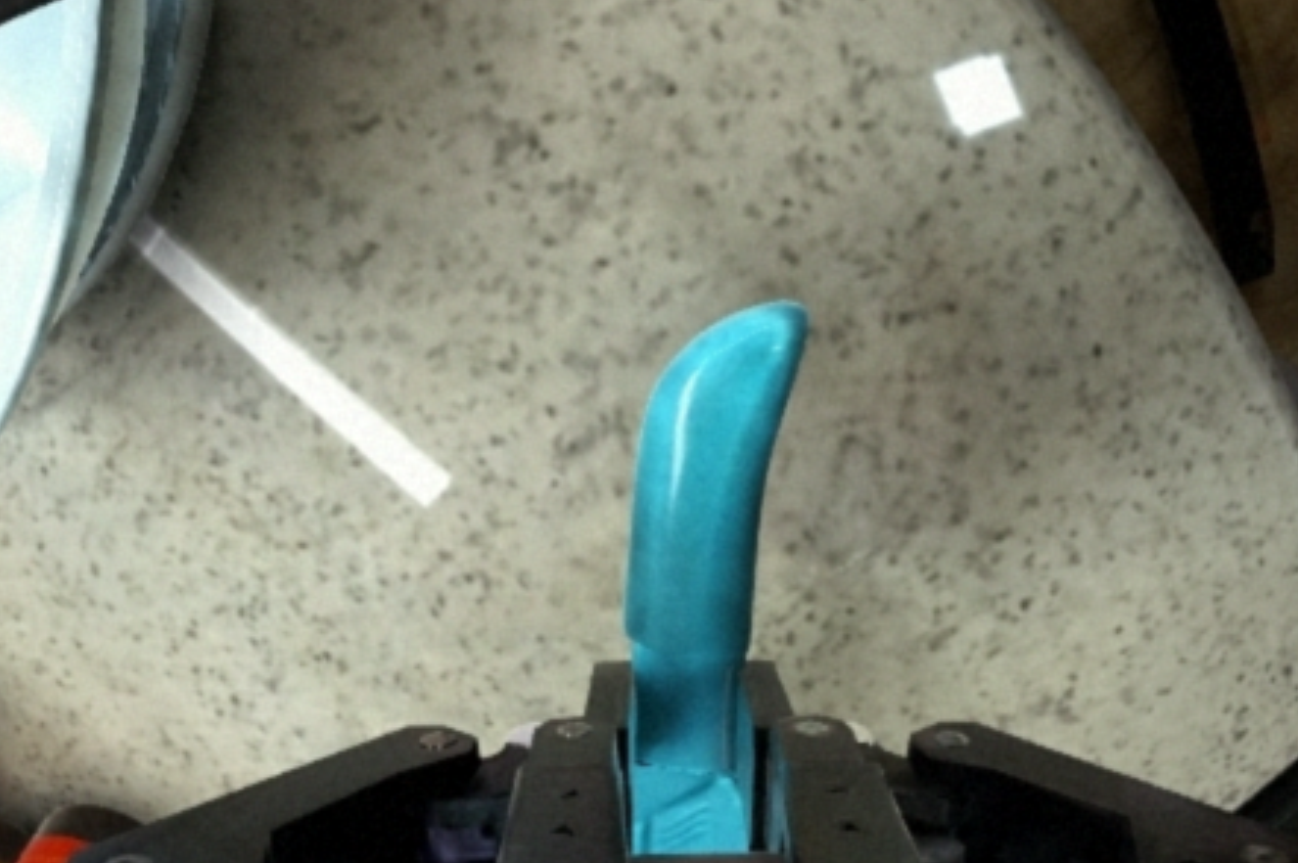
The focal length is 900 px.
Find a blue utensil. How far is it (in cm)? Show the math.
Position in the image: (700, 465)
Edges: (631, 519), (757, 539)
Apparent size = √((757 − 631)² + (539 − 519)²) = 128 px
Actual size ≈ 2.0 cm
Distance from the camera = focal length × actual size / apparent size = 900 × 2.0 / 128 = 14.1 cm
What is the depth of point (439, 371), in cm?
19.9
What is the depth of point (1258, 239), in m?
0.907
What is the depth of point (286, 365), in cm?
19.7
